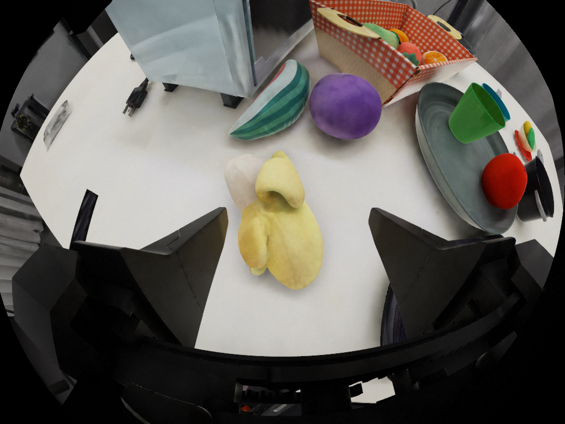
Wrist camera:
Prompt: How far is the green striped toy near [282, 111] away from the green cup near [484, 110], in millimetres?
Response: 262 mm

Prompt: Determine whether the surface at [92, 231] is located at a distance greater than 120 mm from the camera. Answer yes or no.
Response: yes

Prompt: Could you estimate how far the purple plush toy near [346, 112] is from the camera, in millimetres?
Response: 168 mm

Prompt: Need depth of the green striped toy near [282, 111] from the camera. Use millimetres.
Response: 186 mm

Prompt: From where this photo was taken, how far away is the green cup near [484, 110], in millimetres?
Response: 141 mm

